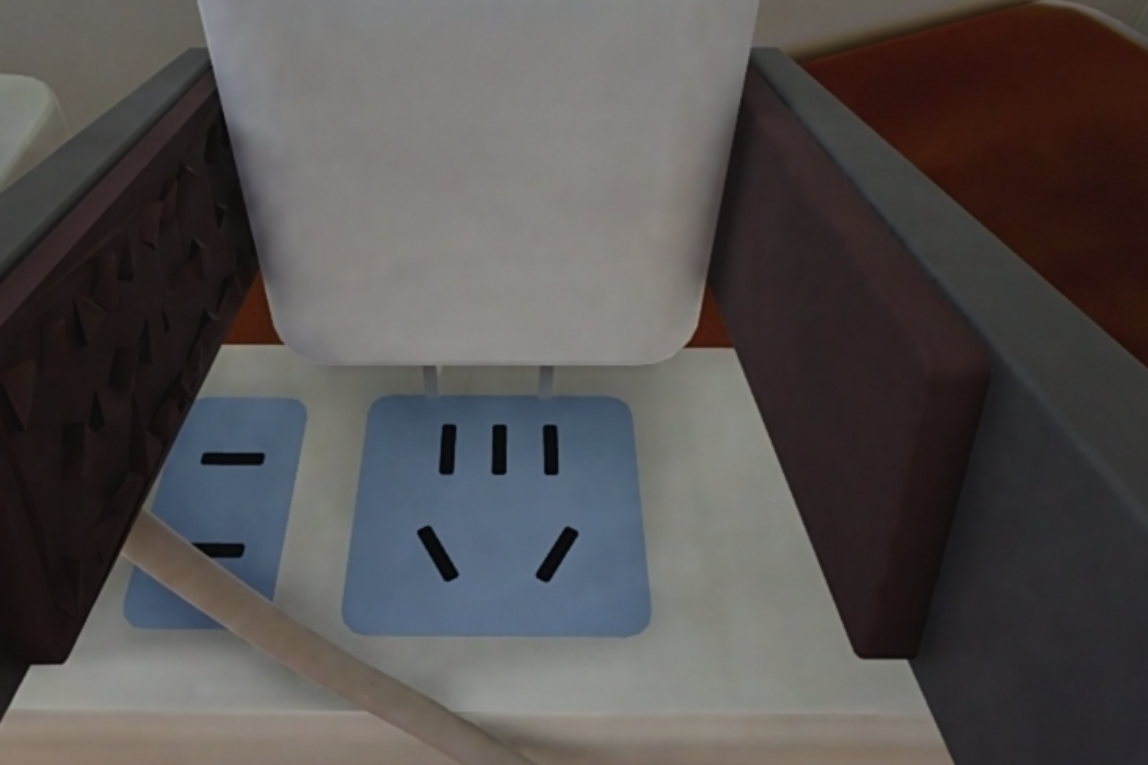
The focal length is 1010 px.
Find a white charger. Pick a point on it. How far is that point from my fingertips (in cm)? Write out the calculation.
Where the fingertips would meet: at (485, 156), depth ≈ 9.7 cm
White charger: at (444, 24), depth ≈ 7.0 cm
Forward = object depth − fingertip depth = 7.0 − 9.7 = -2.7 cm
Right of the fingertips ≈ -0.2 cm
Down from the fingertips ≈ -0.5 cm
Distance = √(forward² + right² + down²) = √((-2.7)² + (-0.2)² + (-0.5)²) = 2.8 cm
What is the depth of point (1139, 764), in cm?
3.5
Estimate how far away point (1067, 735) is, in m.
0.039
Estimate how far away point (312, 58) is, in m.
0.072
